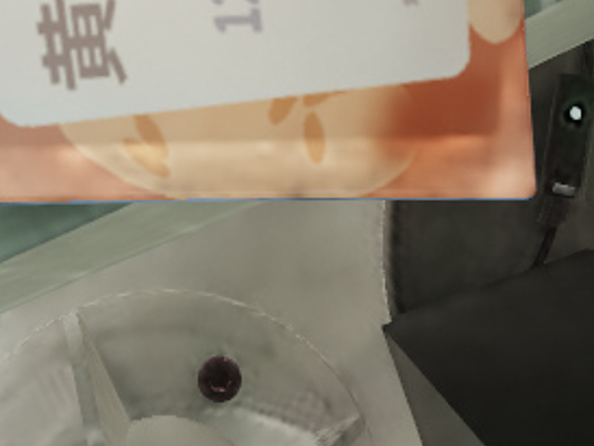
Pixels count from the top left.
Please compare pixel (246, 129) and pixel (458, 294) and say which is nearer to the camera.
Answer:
That would be pixel (246, 129).
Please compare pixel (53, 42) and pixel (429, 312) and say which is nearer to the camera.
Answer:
That would be pixel (53, 42).
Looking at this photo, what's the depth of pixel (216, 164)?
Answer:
Its depth is about 241mm.
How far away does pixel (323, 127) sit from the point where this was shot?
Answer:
About 241mm from the camera.
